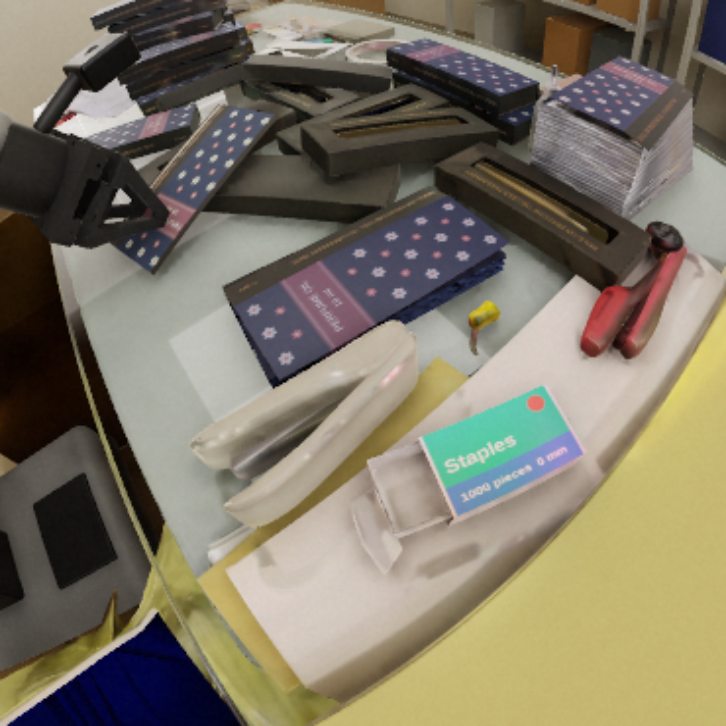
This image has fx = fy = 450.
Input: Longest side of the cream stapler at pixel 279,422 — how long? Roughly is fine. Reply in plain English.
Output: It measures roughly 10 cm.
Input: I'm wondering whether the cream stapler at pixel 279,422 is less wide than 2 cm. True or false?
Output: False
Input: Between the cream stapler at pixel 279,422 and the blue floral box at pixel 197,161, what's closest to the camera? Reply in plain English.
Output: The cream stapler sits closer.
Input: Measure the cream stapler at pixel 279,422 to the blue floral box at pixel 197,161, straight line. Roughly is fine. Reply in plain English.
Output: Looks like 25 cm.
